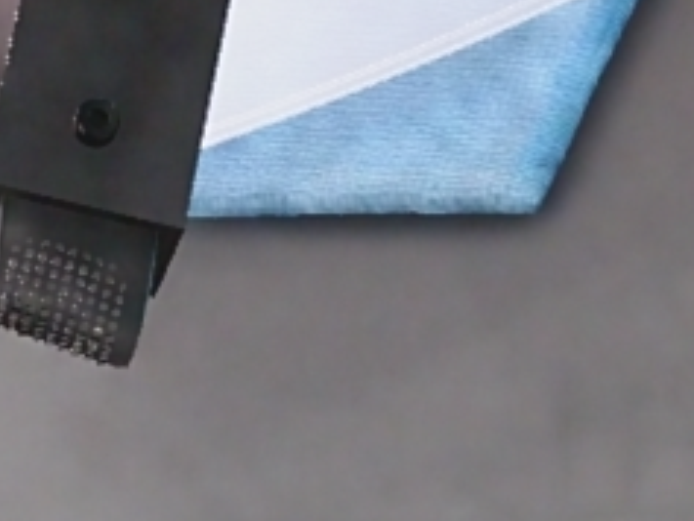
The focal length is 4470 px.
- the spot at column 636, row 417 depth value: 90.6 cm
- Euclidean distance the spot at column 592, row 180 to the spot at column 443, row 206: 3.3 cm
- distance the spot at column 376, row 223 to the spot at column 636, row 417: 10.4 cm
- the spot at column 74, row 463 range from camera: 93.6 cm
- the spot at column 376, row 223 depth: 98.6 cm
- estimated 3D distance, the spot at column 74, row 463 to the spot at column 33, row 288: 26.6 cm
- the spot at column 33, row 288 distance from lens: 67.4 cm
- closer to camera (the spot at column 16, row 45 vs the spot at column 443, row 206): the spot at column 16, row 45
